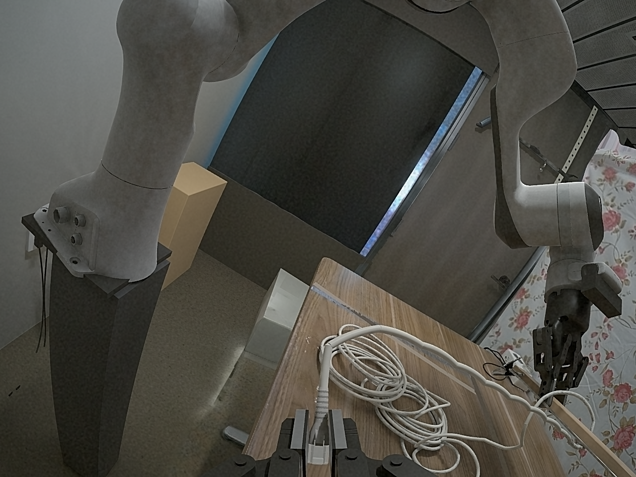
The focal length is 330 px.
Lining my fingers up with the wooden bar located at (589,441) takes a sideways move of 30 cm to the right.
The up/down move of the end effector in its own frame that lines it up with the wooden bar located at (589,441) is 13 cm down.
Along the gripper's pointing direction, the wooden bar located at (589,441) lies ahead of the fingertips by 6 cm.
